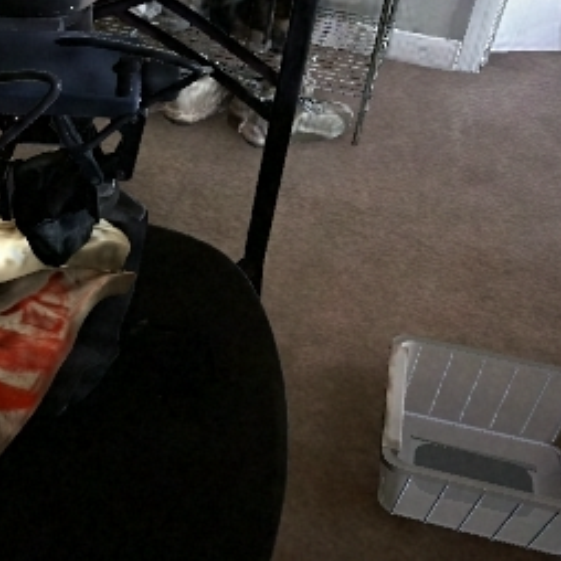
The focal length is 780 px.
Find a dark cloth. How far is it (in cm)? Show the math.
Location: (91, 354)
Edges: (73, 348), (109, 368)
Apparent size = √((109 − 73)² + (368 − 348)²) = 41 px
True size ≈ 3.8 cm
Distance = focal length × true size / apparent size = 780 × 3.8 / 41 = 72.3 cm
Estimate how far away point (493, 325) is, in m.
1.445
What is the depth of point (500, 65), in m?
2.135
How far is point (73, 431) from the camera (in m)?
0.707
